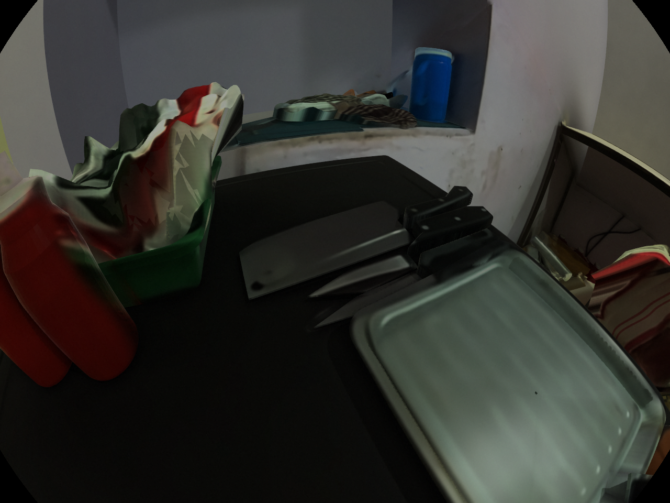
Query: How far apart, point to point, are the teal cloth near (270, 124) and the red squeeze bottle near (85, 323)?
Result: 47.3 cm
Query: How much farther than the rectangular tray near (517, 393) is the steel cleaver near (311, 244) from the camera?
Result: 10.6 cm
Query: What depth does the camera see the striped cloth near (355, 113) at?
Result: 45.8 cm
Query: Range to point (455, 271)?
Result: 17.3 cm
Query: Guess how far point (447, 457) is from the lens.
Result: 9.3 cm
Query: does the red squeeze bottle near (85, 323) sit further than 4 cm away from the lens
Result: yes
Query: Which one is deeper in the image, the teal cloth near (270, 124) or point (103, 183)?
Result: the teal cloth near (270, 124)
